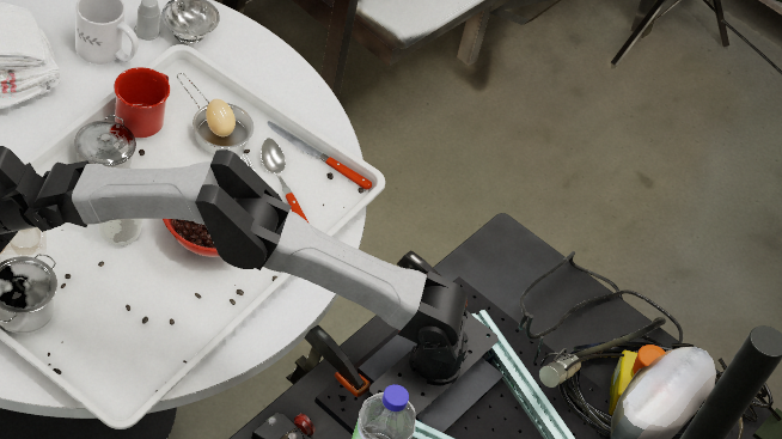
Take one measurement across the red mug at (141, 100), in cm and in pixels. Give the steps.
Physical size ~ 11.4 cm
Endpoints: (141, 66), (141, 137)
Size in the image = 137 - 66 = 71 px
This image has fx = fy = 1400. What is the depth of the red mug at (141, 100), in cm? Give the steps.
Depth = focal length * physical size / size in the image = 1400 * 11.4 / 71 = 224.8 cm
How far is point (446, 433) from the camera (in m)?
1.828
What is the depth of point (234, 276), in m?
2.134
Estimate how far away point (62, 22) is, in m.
2.448
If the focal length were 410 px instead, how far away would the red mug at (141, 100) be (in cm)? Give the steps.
Depth = focal length * physical size / size in the image = 410 * 11.4 / 71 = 65.8 cm
